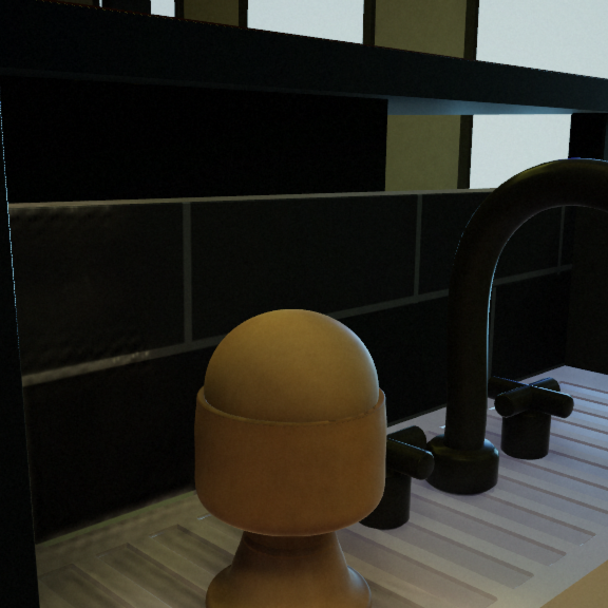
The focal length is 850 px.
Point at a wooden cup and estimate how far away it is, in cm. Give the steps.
Pixel: (320, 471)
Edges: (198, 497), (381, 497)
Span in the image = 381 - 198 = 183 px
Actual span ≈ 4.3 cm
Depth = focal length * actual span / span in the image = 850 * 4.3 / 183 = 20.0 cm
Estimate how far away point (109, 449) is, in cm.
25.7
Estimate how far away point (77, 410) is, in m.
0.247
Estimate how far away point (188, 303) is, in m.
0.270
